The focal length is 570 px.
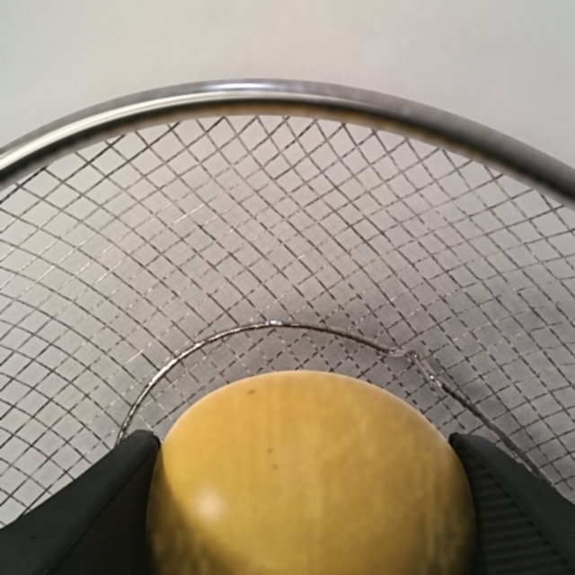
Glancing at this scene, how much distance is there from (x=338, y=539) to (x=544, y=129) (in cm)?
12.9

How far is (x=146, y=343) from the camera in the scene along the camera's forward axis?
171 mm

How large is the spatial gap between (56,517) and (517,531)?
7.0cm

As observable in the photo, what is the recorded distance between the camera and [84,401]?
0.568 ft

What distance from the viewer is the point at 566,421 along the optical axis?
0.560ft

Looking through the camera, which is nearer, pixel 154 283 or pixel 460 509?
pixel 460 509

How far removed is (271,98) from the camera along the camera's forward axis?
98 millimetres

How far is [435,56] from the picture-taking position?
16.3cm

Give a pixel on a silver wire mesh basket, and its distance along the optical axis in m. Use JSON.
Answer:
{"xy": [224, 91], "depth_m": 0.098}

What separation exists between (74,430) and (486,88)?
157mm

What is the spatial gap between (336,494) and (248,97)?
0.07m

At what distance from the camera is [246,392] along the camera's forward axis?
0.11 meters

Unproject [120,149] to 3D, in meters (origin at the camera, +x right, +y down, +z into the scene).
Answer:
(-0.048, -0.040, 0.167)

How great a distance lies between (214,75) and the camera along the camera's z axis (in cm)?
16.4

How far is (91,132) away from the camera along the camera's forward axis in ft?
0.33

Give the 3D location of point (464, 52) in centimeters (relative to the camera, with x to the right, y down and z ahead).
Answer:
(5.0, -6.6, 16.2)

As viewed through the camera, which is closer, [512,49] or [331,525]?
[331,525]
